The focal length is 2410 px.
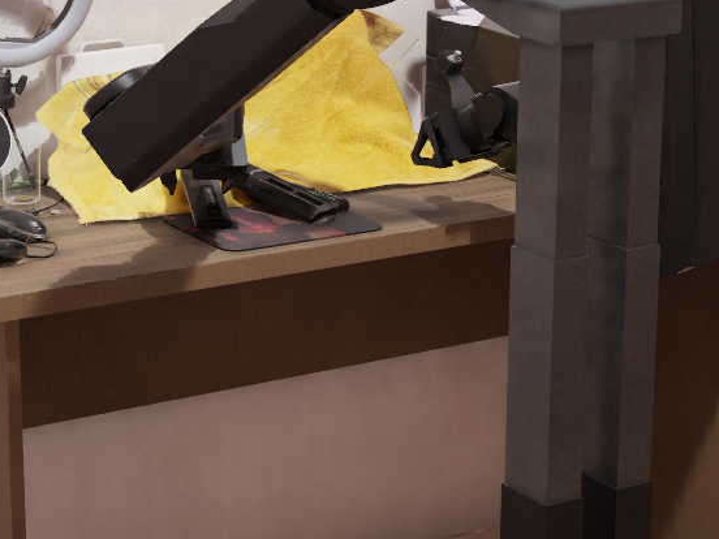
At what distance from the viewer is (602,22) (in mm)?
2405

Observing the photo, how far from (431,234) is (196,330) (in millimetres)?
492

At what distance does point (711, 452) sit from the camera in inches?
145.21

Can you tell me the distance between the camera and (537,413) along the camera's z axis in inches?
99.11

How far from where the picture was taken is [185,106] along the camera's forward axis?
2527mm

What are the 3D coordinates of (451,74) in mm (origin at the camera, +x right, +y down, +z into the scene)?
(116, -246, 3048)

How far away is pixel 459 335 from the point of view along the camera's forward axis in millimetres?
3686

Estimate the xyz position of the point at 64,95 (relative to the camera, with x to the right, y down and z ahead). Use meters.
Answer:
(-0.392, -0.231, 3.214)

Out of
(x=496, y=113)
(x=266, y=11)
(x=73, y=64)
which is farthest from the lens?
(x=73, y=64)

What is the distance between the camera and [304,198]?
3.109 metres

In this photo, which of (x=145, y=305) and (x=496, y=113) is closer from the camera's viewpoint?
(x=496, y=113)

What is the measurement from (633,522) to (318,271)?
1.023 metres

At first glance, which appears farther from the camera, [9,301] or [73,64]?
[73,64]

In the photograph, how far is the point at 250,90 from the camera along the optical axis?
2510mm

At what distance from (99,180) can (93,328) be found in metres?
0.257

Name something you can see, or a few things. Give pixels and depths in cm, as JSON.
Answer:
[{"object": "clear container", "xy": [28, 155], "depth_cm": 315.6}, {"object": "black remote", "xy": [304, 210], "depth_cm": 307.5}, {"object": "black wired mouse", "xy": [28, 229], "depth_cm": 298.0}]

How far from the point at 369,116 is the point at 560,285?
3.118 feet

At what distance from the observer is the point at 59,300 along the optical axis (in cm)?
280.9
